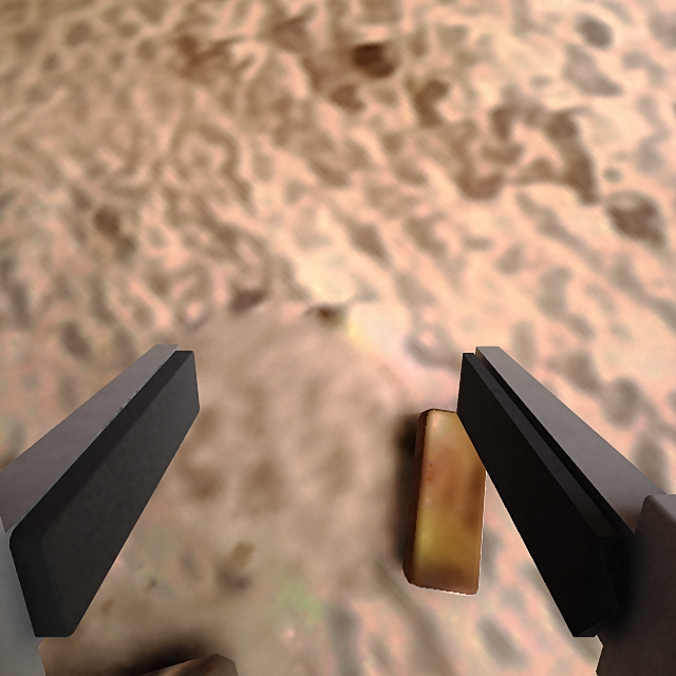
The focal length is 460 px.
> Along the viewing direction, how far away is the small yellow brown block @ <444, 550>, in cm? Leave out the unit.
13.6
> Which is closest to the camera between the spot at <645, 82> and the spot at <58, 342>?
spot at <58, 342>
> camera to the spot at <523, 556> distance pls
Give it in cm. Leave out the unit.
15.0
